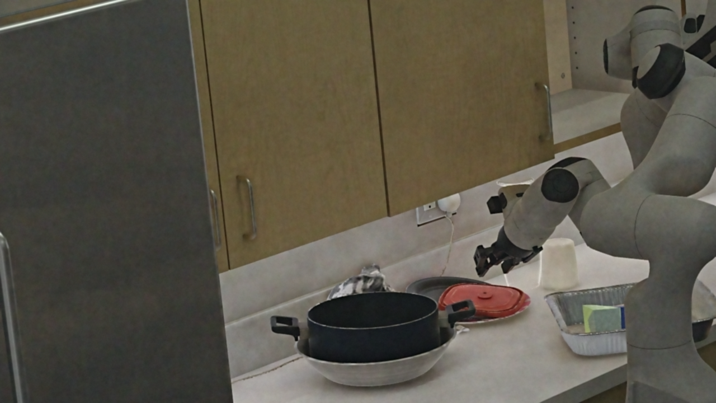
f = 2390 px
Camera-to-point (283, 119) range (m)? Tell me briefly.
Its depth is about 4.0 metres.
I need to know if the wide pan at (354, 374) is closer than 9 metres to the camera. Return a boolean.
True
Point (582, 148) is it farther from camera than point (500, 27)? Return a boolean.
True
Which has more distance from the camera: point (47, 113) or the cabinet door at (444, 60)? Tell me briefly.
It's the cabinet door at (444, 60).
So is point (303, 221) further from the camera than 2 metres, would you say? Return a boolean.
True
